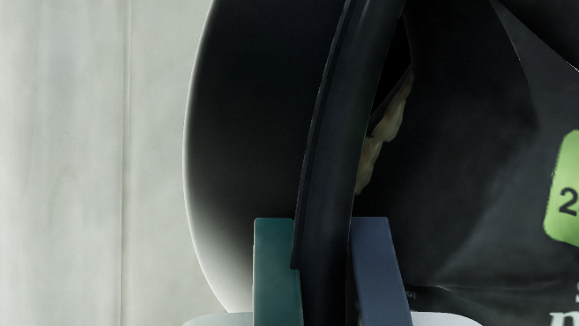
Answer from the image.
I need to know which is nearer the camera, point (282, 135) or point (177, 148).
point (282, 135)

How far into the scene is point (233, 33), counting from the camera in metres? Roughly is fine.
roughly 0.19 m

Find the depth of point (61, 208). Use metres. Roughly is fine.
roughly 0.27 m

